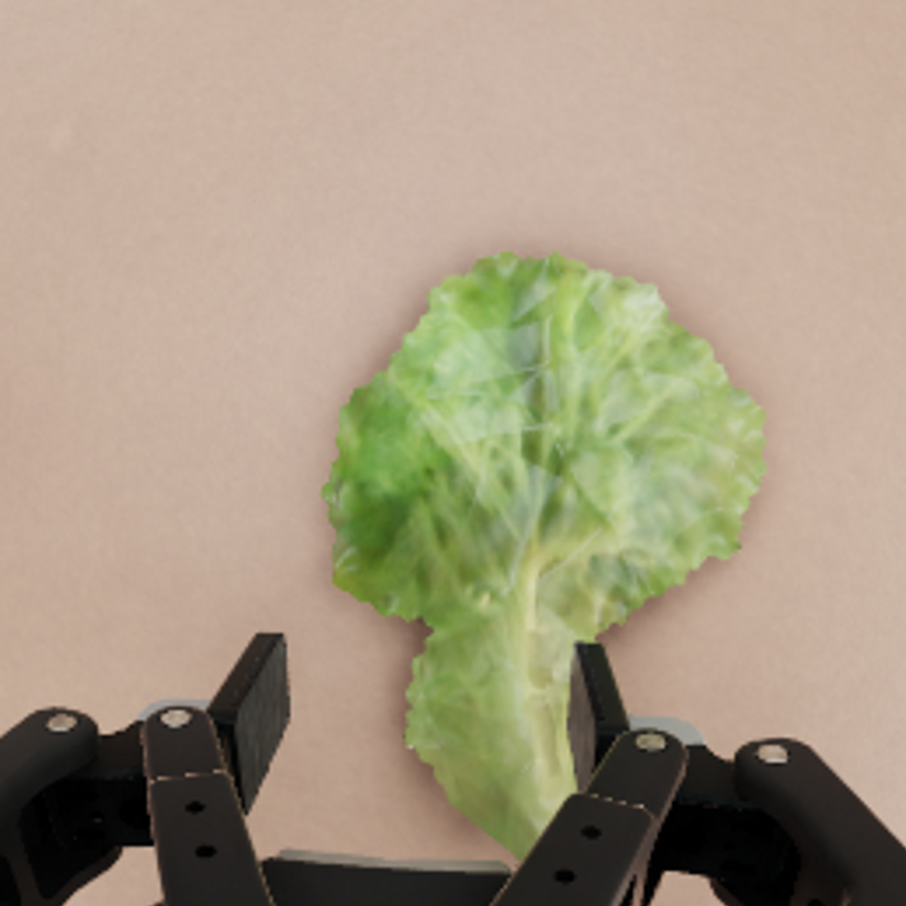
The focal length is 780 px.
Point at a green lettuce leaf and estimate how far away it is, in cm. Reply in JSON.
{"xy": [533, 522], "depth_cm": 20.9}
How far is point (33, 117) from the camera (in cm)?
23.4
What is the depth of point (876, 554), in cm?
22.5
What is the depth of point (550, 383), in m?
0.211
